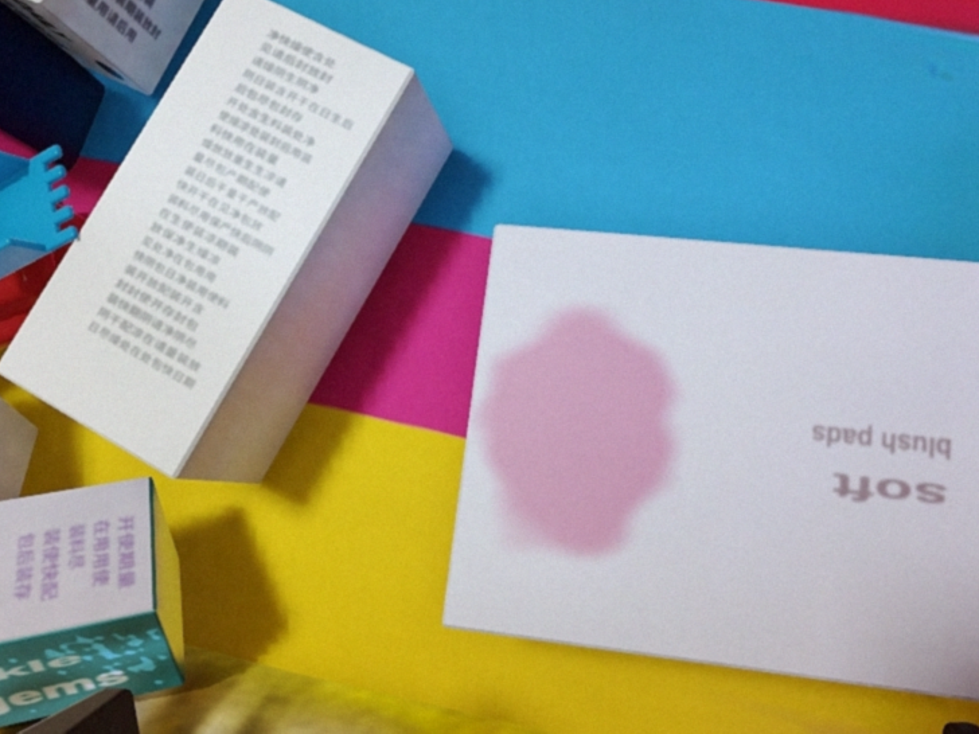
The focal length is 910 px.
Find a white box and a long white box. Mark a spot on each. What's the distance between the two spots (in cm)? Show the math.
White box: at (585, 518), depth ≈ 15.2 cm
Long white box: at (241, 157), depth ≈ 16.7 cm
Offset in the image plane ≈ 8.8 cm
Depth offset = 16.7 − 15.2 = 1.5 cm
Total distance = √(offset in the image plane² + depth offset²) = √(8.8² + 1.5²) = 8.9 cm
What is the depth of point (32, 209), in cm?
17.1
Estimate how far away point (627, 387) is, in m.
0.155
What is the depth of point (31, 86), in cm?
18.9
